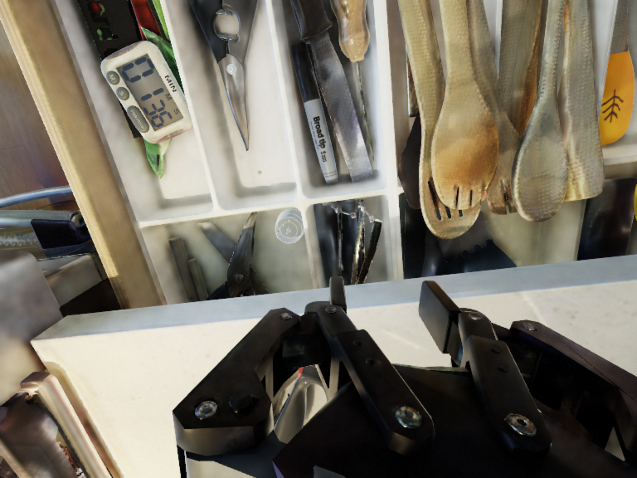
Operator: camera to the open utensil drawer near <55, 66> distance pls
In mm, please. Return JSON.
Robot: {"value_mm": 250}
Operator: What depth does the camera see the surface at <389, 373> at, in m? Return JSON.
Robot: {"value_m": 0.080}
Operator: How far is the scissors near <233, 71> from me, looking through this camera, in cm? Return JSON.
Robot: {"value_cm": 29.6}
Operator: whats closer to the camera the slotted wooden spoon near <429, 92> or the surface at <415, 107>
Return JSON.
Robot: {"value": "slotted wooden spoon near <429, 92>"}
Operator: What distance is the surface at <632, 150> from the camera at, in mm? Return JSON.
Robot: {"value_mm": 288}
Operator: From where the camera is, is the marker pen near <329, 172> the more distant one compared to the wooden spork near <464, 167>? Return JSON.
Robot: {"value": true}
